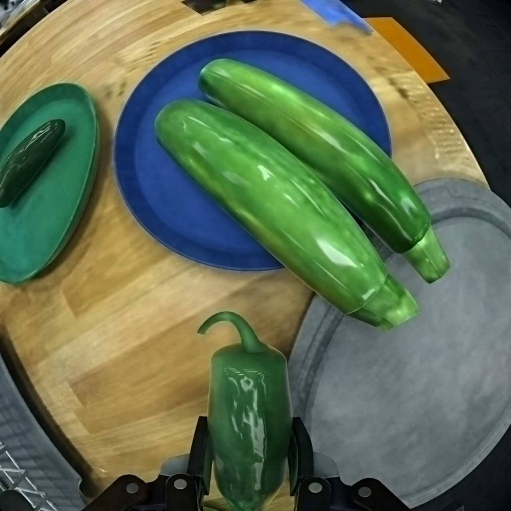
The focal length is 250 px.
**Question:** What's the depth to the small pepper at 48,135? (Unit: mm) Answer in a sentence.
**Answer:** Relative to the camera, the small pepper at 48,135 sits at a depth of 130mm.

**Question:** To have my jaws aim straight at the long green vegetable at 250,154, which way in my camera view: up or down? Answer in a sentence.
**Answer:** Seen from the hand camera, aiming at the long green vegetable at 250,154 calls for a shift up.

**Question:** offset fingertips→the zucchini at 388,216, gripper frame, all three axes
(Unit: mm) Answer in a sentence.
**Answer:** For the tool tip to get to the zucchini at 388,216, move it 64mm to the right, 109mm up and 12mm forward.

**Question:** The gripper should point straight at the small pepper at 48,135. How far must it move in each in-plane direction? (Unit: mm) Answer in a sentence.
**Answer:** Pointing the fingers straight at the small pepper at 48,135 calls for a shift of 159mm to the left and 180mm up.

**Question:** how far forward along the gripper's pointing direction is the long green vegetable at 250,154 relative to the finger tips
(Unit: mm) Answer in a sentence.
**Answer:** In the gripper's forward direction, the gap from the tips to the long green vegetable at 250,154 measures 14mm.

